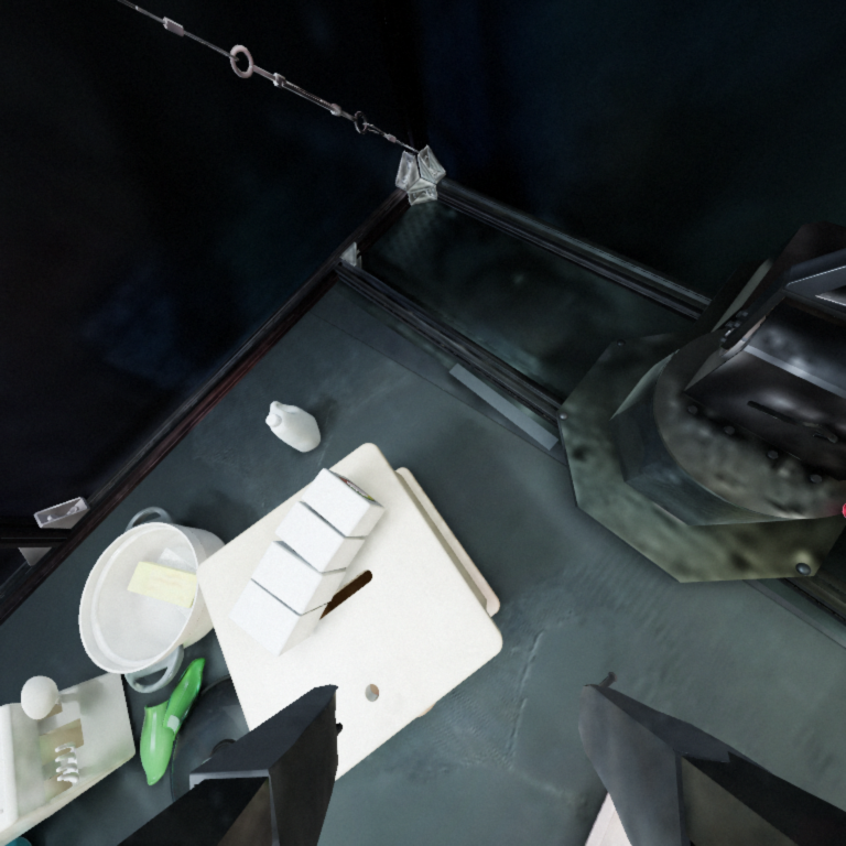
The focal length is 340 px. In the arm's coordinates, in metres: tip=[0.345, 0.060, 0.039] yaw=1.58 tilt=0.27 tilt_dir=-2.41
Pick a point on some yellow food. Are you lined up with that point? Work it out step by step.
Yellow food: at (184, 583)
Going straight down, the gripper lands at: (477, 605)
Gap right in the picture ≈ -0.263 m
Gap up in the picture ≈ -0.004 m
Picture right, in the arm's axes = (cos(yaw), sin(yaw)) = (cos(1.58), sin(1.58)) = (-0.009, 1.000)
Picture up, in the arm's axes = (-sin(yaw), cos(yaw)) = (-1.000, -0.009)
Move = gap right * picture right + gap up * picture up = -0.263 * (-0.009, 1.000) + (-0.004) * (-1.000, -0.009) = (0.006, -0.263) m
New position = tip + move = (0.345, 0.060) + (0.006, -0.263) = (0.351, -0.203) m
Distance to move = sqrt(0.006^2 + (-0.263)^2) = 0.263 m
Lined up (within 0.02 m)? 0.263 >= 0.02, so no
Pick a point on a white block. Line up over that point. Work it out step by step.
White block: at (257, 616)
Going straight down, the gripper lands at: (477, 605)
Gap right in the picture ≈ -0.113 m
Gap up in the picture ≈ -0.004 m
Picture right, in the arm's axes = (cos(yaw), sin(yaw)) = (cos(1.58), sin(1.58)) = (-0.009, 1.000)
Picture up, in the arm's axes = (-sin(yaw), cos(yaw)) = (-1.000, -0.009)
Move = gap right * picture right + gap up * picture up = -0.113 * (-0.009, 1.000) + (-0.004) * (-1.000, -0.009) = (0.005, -0.113) m
New position = tip + move = (0.345, 0.060) + (0.005, -0.113) = (0.350, -0.053) m
Distance to move = sqrt(0.005^2 + (-0.113)^2) = 0.113 m
Lined up to begin with (within 0.02 m)? 0.113 >= 0.02, so no
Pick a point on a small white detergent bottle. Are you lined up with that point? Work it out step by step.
Small white detergent bottle: at (292, 426)
Going straight down, the gripper lands at: (477, 605)
Gap right in the picture ≈ -0.170 m
Gap up in the picture ≈ 0.136 m
Picture right, in the arm's axes = (cos(yaw), sin(yaw)) = (cos(1.58), sin(1.58)) = (-0.009, 1.000)
Picture up, in the arm's axes = (-sin(yaw), cos(yaw)) = (-1.000, -0.009)
Move = gap right * picture right + gap up * picture up = -0.170 * (-0.009, 1.000) + 0.136 * (-1.000, -0.009) = (-0.134, -0.171) m
New position = tip + move = (0.345, 0.060) + (-0.134, -0.171) = (0.211, -0.111) m
Distance to move = sqrt((-0.134)^2 + (-0.171)^2) = 0.217 m
Lined up (within 0.02 m)? 0.217 >= 0.02, so no
